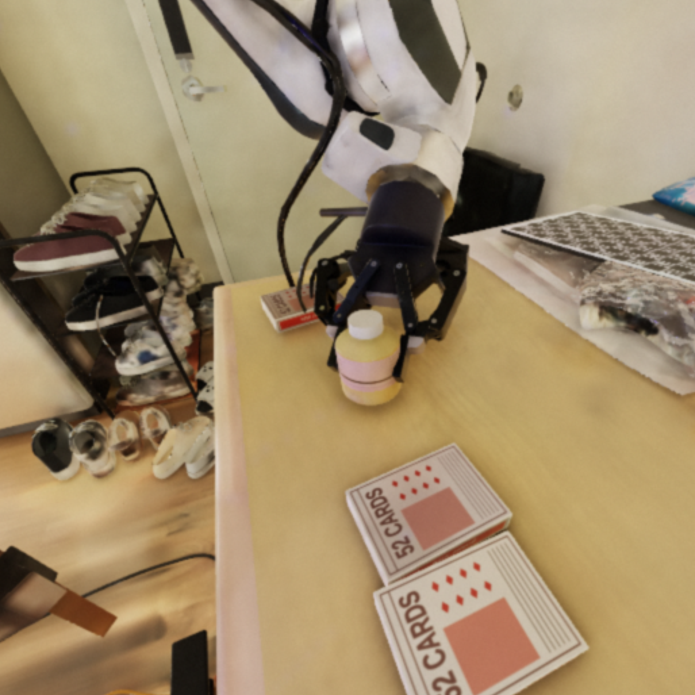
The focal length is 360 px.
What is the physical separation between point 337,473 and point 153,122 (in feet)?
6.154

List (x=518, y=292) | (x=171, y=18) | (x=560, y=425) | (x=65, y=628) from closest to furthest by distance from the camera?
(x=560, y=425) < (x=518, y=292) < (x=65, y=628) < (x=171, y=18)

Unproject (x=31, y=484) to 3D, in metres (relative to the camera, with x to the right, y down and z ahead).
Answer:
(-1.009, 0.472, 1.258)

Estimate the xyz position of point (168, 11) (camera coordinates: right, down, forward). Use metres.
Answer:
(-0.602, -1.157, 1.492)

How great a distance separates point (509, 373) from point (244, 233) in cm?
185.4

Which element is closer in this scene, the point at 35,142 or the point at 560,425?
the point at 560,425

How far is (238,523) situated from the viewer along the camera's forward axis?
0.250 metres

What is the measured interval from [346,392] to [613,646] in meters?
0.240

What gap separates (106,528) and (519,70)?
5.930 ft

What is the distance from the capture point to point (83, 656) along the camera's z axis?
834 mm

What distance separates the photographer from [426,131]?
340 mm

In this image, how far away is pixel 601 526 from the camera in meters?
0.213

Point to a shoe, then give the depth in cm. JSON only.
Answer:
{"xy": [148, 348], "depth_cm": 131.2}

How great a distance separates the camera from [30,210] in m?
1.411

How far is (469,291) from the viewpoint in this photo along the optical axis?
0.476 meters

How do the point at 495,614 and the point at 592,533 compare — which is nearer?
the point at 495,614

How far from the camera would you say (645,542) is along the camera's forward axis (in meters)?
0.201

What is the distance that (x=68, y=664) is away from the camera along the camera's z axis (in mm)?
825

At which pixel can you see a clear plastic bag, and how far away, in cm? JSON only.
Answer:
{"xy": [687, 318], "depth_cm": 31.7}
